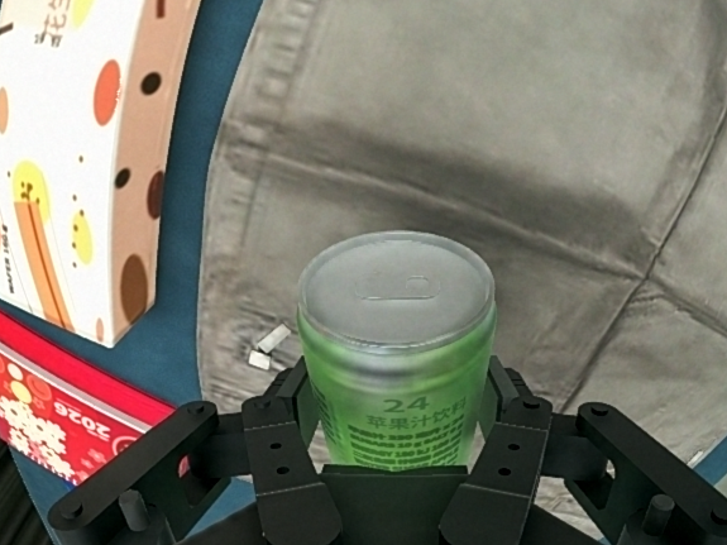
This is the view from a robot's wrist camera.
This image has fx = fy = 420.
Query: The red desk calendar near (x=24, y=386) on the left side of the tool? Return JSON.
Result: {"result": true}
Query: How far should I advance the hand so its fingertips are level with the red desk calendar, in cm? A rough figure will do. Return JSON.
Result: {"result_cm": 7}
